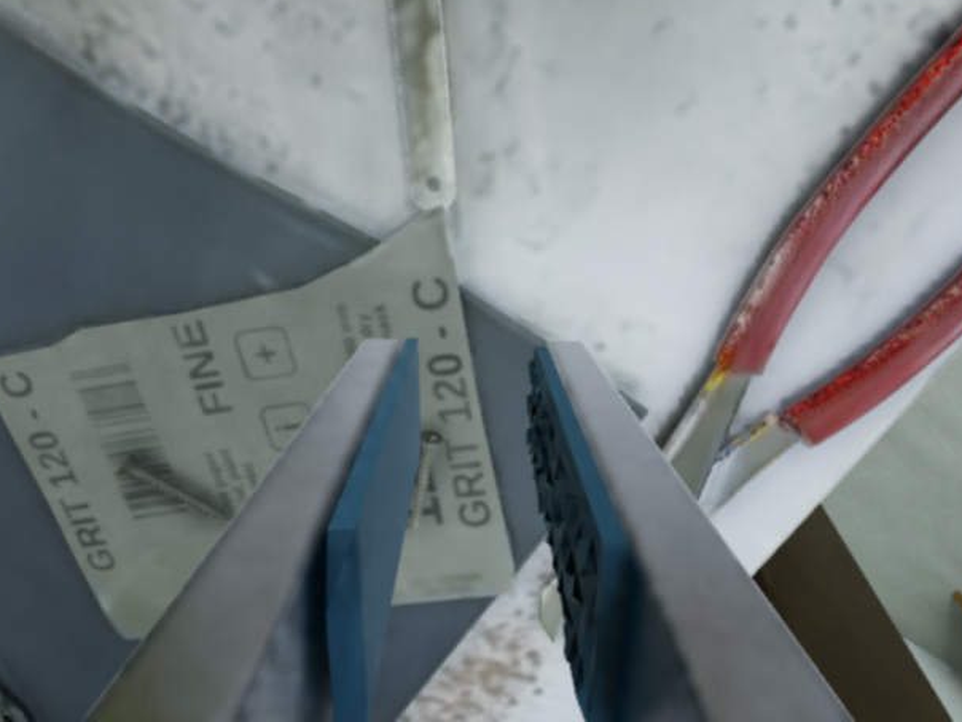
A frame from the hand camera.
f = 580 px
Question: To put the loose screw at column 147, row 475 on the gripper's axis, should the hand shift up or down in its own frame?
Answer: down

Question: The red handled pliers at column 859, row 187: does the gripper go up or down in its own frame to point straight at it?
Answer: up

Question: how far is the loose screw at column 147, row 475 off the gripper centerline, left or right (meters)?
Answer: left: 0.10 m

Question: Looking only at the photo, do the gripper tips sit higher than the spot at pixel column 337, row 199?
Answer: no

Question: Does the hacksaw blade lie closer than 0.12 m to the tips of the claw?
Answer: yes

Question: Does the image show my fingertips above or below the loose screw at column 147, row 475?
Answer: above

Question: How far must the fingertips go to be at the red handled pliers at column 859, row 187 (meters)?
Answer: about 0.12 m

